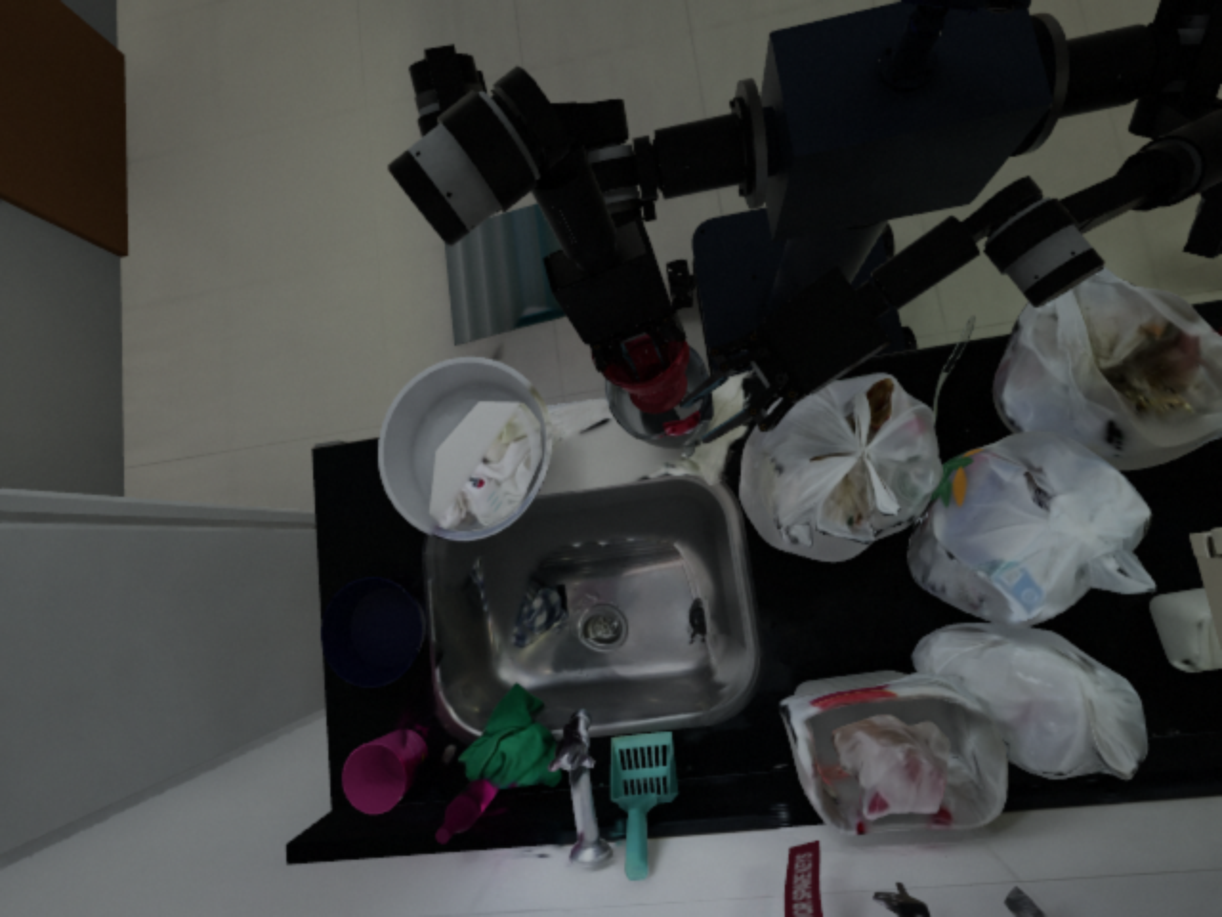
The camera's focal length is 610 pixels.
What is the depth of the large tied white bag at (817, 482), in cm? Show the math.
True span ≈ 25.5 cm
Endpoints: (750, 520), (933, 419)
Span in the image = √((933 - 750)² + (520 - 419)²) = 209 px
Depth = focal length × true span / span in the image = 610 × 25.5 / 209 = 74.4 cm
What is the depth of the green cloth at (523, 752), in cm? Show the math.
True span ≈ 13.6 cm
Endpoints: (486, 726), (560, 779)
Span in the image = √((560 - 486)² + (779 - 726)²) = 91 px
Depth = focal length × true span / span in the image = 610 × 13.6 / 91 = 91.2 cm
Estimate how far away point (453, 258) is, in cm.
202.1
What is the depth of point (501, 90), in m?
0.370
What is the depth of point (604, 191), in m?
0.870
